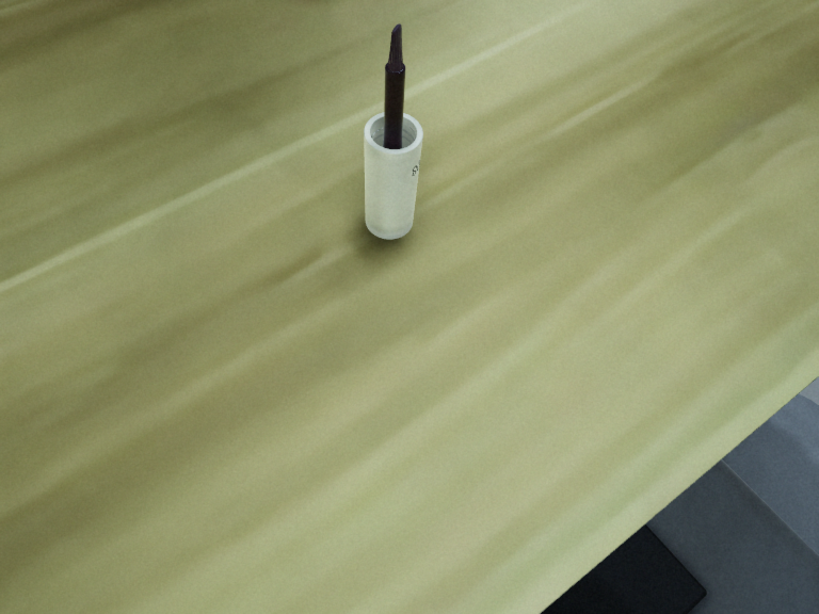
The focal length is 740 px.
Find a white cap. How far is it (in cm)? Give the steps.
Position in the image: (395, 189)
Edge pixels: (363, 131), (423, 131)
Apparent size = 423 - 363 = 60 px
Physical size ~ 1.7 cm
Distance from the camera = focal length * physical size / apparent size = 740 * 1.7 / 60 = 21.0 cm
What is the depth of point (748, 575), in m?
0.729
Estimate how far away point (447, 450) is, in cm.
20.3
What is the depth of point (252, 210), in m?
0.243
